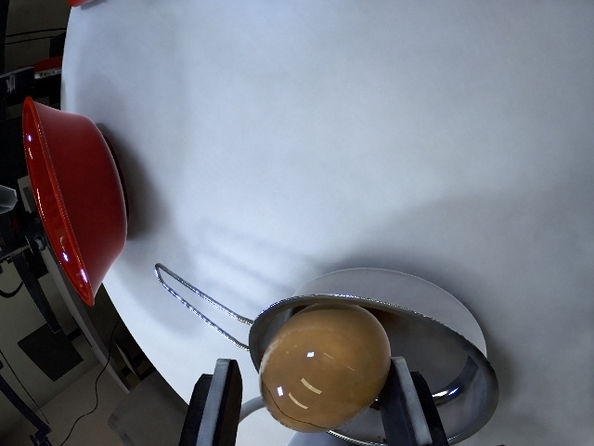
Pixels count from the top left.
Out of the red bowl at (56, 164) and the spot at (561, 228), which one is the farther away?
The red bowl at (56, 164)
Out of the spot at (343, 48) and the spot at (213, 197), which one is the farther away?
The spot at (213, 197)
Out of the small silver pan at (468, 373) and the spot at (398, 435), which one is the farther away?
The small silver pan at (468, 373)
Out of the spot at (151, 157) and the spot at (310, 24), which one is the farther away?
The spot at (151, 157)
Out of the spot at (22, 98) and the brown egg at (307, 359), which one is the farther away?
The spot at (22, 98)
So how far is the brown egg at (307, 359) from the red bowl at (56, 164)?
Around 14.6 centimetres
Please estimate how far the small silver pan at (468, 373) lies from the spot at (561, 228).
Around 6.9 centimetres
